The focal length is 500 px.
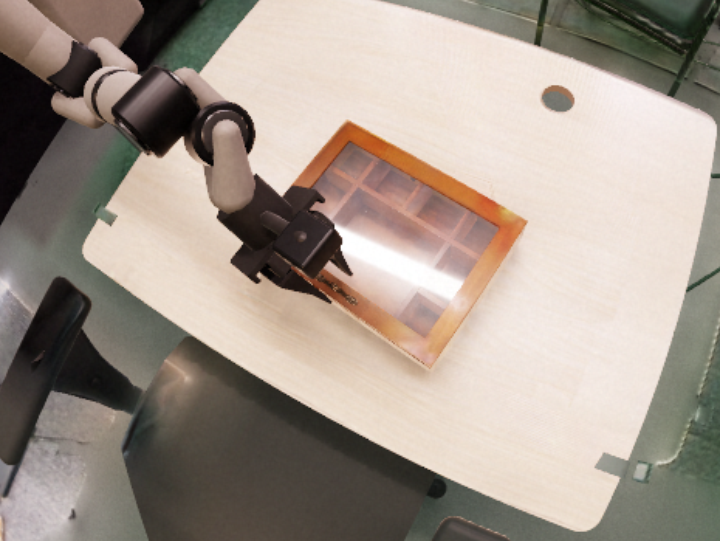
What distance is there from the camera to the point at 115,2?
2.309 ft

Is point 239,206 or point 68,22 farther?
point 68,22

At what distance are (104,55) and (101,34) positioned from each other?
25.7 centimetres

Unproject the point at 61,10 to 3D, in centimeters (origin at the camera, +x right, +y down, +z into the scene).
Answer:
(-48.2, -39.7, 60.9)

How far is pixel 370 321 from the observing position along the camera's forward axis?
522 millimetres

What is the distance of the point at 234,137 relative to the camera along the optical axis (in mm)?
388

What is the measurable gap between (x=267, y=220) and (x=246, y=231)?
1.10 inches

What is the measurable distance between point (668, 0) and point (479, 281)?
1003mm

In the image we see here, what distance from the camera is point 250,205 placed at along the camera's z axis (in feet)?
1.39

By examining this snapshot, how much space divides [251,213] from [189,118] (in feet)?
0.32

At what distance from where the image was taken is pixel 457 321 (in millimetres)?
506

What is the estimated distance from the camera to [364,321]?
0.53 m

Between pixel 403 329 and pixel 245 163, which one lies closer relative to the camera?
pixel 245 163

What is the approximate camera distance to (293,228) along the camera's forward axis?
0.39 m

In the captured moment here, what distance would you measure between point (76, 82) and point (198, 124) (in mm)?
281

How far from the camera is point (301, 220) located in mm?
391

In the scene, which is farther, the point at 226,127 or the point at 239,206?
the point at 239,206

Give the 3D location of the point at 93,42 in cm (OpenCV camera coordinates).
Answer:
(-35.5, -28.9, 53.8)

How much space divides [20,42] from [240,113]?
0.35 metres

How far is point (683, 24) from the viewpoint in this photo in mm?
898

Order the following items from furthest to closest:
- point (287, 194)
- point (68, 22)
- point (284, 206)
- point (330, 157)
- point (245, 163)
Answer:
point (68, 22), point (330, 157), point (287, 194), point (284, 206), point (245, 163)

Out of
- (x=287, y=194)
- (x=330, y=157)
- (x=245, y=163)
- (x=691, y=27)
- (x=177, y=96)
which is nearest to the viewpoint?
(x=177, y=96)

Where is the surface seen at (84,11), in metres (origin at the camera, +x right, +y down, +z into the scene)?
(-0.464, -0.414, 0.653)
